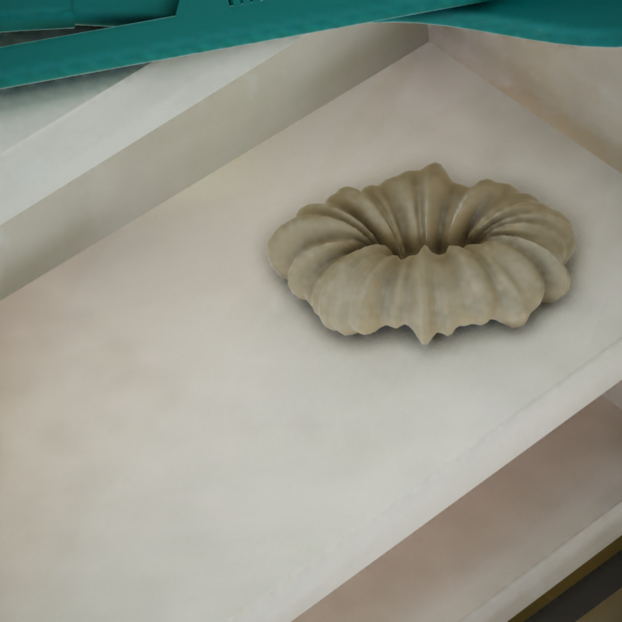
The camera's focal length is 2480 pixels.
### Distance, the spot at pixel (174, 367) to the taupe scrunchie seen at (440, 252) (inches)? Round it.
3 inches.

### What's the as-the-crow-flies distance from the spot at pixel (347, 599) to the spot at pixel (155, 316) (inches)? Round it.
4 inches.

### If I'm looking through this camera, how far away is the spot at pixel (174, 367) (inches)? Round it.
24 inches.

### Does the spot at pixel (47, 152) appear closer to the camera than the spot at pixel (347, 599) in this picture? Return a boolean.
True

